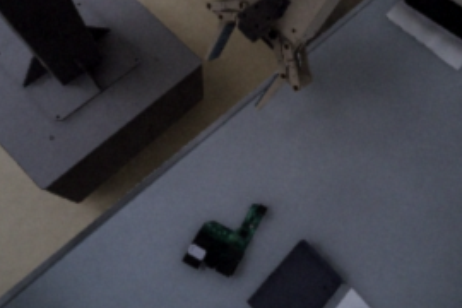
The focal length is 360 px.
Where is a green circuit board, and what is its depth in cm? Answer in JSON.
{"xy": [209, 250], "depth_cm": 43.5}
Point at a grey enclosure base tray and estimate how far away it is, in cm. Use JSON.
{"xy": [295, 278], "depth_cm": 44.1}
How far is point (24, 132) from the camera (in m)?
0.87
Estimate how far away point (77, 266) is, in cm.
41.0
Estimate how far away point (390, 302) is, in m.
0.45
